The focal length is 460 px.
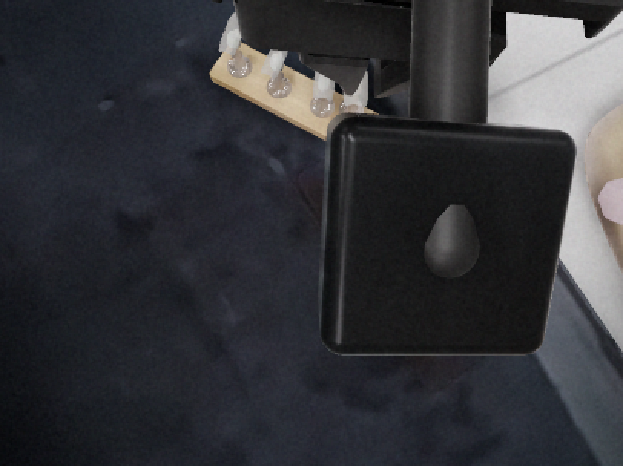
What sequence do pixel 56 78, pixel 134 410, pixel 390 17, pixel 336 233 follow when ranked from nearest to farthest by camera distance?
pixel 336 233 < pixel 390 17 < pixel 134 410 < pixel 56 78

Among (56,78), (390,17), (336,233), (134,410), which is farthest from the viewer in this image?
(56,78)

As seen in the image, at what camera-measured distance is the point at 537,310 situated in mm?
78

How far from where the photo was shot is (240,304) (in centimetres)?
21.6

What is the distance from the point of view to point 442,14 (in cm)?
7.3

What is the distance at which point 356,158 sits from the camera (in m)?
0.07

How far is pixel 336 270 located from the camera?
7.6 cm

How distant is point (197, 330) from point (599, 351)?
190 millimetres

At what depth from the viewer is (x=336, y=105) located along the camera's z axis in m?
0.23

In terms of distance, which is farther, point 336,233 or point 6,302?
point 6,302

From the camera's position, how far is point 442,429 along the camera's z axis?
20.6 cm

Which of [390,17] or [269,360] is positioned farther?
[269,360]

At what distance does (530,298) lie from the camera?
0.08m

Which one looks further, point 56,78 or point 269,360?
point 56,78

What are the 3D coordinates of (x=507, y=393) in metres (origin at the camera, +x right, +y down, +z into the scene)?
(0.091, 0.074, 0.209)

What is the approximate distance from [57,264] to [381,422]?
15.9 centimetres

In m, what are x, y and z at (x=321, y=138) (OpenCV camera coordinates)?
(0.006, -0.047, 0.230)

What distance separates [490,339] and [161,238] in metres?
0.17

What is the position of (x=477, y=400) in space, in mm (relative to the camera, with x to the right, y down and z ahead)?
(77, 77, 208)

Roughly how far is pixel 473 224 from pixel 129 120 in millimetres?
204

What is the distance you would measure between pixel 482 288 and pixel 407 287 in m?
0.01

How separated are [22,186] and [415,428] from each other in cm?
20.9

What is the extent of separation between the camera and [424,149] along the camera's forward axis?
0.231ft
